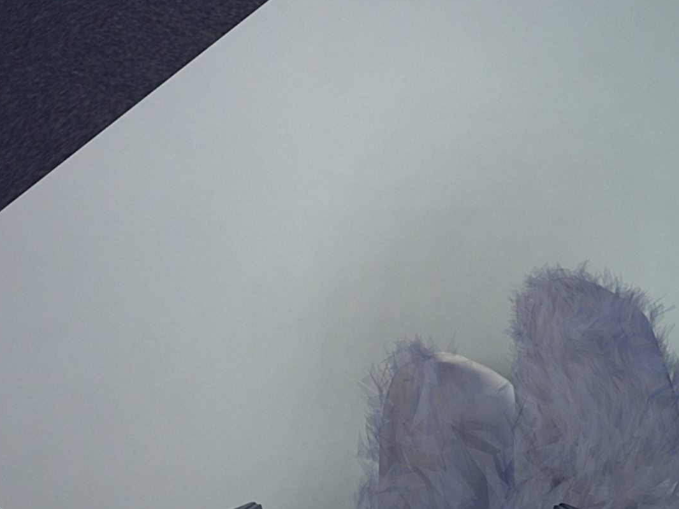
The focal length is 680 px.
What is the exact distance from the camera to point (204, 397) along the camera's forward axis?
0.329 meters

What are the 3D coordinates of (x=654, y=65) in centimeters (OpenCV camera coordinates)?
(20.2, -12.1, 42.9)

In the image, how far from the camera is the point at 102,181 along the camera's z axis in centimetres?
41.1

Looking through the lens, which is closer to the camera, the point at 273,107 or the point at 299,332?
the point at 299,332

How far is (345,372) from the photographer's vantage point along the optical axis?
33.0 centimetres

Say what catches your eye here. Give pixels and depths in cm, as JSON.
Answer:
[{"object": "purple plush toy", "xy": [595, 409], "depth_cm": 21.3}]

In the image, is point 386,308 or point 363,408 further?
point 386,308

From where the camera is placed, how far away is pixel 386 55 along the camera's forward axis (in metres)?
0.454

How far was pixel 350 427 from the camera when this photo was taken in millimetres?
315

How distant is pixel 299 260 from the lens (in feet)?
1.209

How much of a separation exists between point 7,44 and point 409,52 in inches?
61.14

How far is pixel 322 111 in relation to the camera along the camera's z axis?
42.9 cm

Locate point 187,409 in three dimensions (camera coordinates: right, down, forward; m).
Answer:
(-0.073, 0.074, 0.327)

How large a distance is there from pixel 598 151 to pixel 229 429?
26.0 cm

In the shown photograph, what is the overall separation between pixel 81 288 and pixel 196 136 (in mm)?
119

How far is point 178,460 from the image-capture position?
0.313m

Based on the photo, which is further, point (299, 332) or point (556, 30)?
point (556, 30)

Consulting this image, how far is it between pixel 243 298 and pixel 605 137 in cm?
23.2
